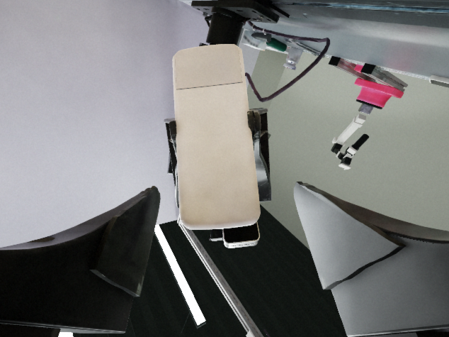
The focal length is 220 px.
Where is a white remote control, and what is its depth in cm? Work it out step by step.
Pixel: (220, 110)
Edges: (176, 143), (252, 135)
Apparent size = √((252 - 176)² + (143 - 135)²) = 76 px
Real size ≈ 5.3 cm
Distance from the camera = focal length · real size / apparent size = 220 · 5.3 / 76 = 15.3 cm
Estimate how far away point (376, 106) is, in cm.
86.1
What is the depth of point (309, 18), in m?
0.376
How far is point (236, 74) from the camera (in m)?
0.157
